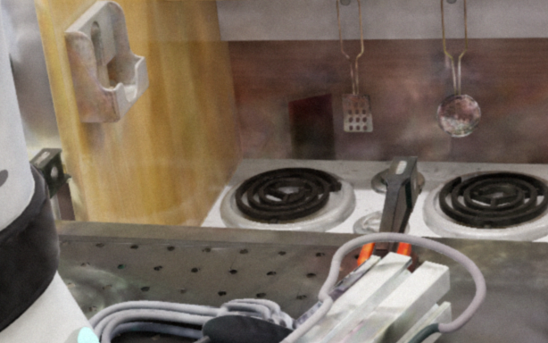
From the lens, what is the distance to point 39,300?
0.527 m

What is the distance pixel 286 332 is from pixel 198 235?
0.214 meters

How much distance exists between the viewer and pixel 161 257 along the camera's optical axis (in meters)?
0.851

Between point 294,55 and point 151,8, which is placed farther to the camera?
point 294,55

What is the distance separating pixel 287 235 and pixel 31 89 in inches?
9.57

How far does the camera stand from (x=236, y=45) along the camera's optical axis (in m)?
1.359

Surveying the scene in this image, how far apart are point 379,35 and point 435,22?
57 millimetres

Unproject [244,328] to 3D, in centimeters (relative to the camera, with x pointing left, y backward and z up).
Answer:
(1.6, -70.4, -8.4)

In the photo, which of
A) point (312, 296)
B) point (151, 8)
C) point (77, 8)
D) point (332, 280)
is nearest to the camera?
point (332, 280)

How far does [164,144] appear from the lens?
46.59 inches

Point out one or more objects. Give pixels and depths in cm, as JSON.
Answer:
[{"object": "hanging utensil", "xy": [368, 106], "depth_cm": 128.4}]

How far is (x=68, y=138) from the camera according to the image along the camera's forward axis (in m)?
0.996

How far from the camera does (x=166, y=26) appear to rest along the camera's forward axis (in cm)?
118.2

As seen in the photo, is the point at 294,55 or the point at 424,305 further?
the point at 294,55

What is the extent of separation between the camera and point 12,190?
0.506 m

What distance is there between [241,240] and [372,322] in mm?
214

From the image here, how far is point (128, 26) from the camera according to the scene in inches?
43.17

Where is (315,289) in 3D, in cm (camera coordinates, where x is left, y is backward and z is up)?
(-2.5, -79.6, -7.2)
